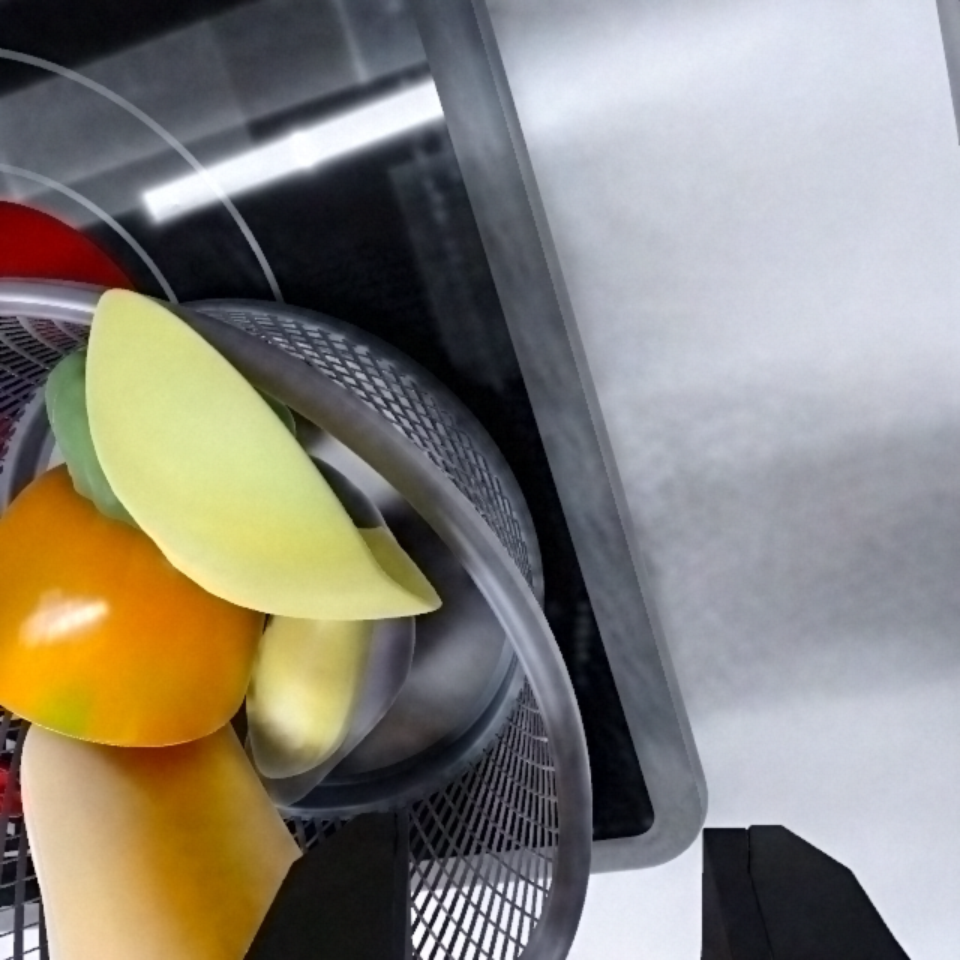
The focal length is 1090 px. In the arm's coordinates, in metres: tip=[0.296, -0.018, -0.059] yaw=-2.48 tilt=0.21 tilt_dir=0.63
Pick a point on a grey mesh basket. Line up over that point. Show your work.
Grey mesh basket: pixel (359, 425)
Going straight down, the gripper lands at: (561, 846)
Offset right in the picture ≈ -0.020 m
Offset up in the picture ≈ 0.045 m
Picture right, in the arm's axes = (cos(yaw), sin(yaw)) = (cos(-2.48), sin(-2.48)) = (-0.789, -0.614)
Picture up, in the arm's axes = (-sin(yaw), cos(yaw)) = (0.614, -0.789)
Move = offset right × picture right + offset up × picture up = -0.020 × (-0.789, -0.614) + 0.045 × (0.614, -0.789) = (0.043, -0.023) m
New position = tip + move = (0.296, -0.018) + (0.043, -0.023) = (0.339, -0.041) m
Distance to move = √(0.043² + (-0.023)²) = 0.049 m
Already lined up (within 0.02 m)? 0.049 ≥ 0.02, so no
